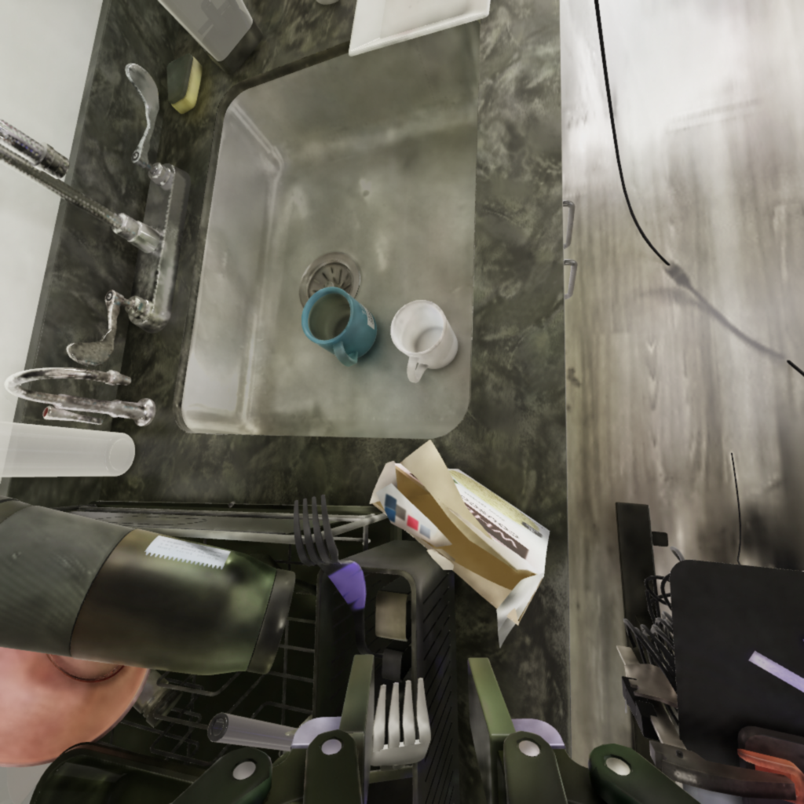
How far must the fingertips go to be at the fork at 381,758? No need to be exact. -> 9 cm
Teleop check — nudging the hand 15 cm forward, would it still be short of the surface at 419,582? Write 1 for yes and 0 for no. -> 0
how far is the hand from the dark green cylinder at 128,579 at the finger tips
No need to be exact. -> 19 cm
